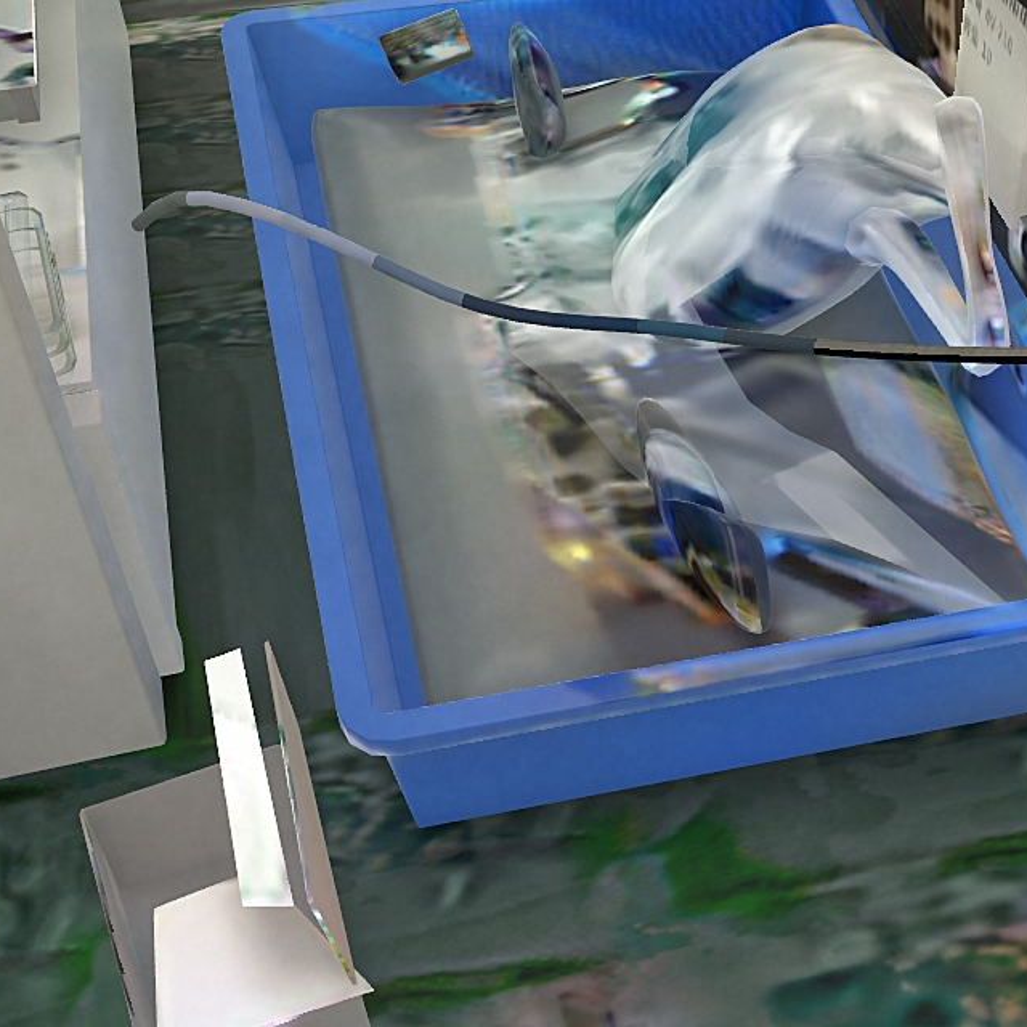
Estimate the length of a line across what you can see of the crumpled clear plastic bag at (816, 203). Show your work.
True size ~ 13.1 cm
Edges: (809, 319), (829, 24)
Size in the image = sqrt((829 - 809)**2 + (319 - 24)**2) = 296 px
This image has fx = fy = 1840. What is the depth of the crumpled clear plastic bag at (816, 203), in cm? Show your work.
Depth = focal length * true size / size in the image = 1840 * 13.1 / 296 = 81.4 cm
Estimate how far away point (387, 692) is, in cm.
65.1
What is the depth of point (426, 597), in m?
0.676
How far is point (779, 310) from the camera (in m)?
0.754
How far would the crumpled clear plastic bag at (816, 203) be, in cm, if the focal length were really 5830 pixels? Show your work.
Depth = focal length * true size / size in the image = 5830 * 13.1 / 296 = 258.0 cm
